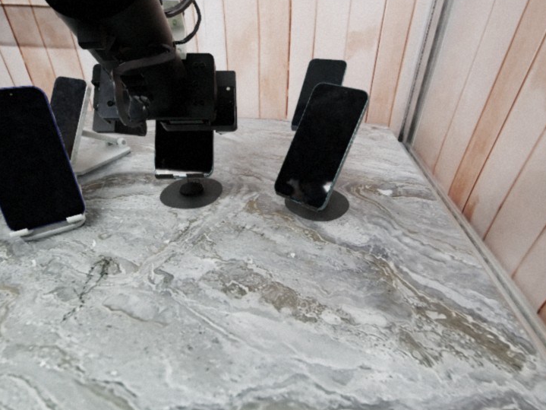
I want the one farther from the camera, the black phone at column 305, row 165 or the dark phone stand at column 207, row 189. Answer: dark phone stand
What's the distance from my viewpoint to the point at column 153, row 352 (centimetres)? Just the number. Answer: 22.8
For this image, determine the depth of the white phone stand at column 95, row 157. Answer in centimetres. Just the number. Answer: 49.0
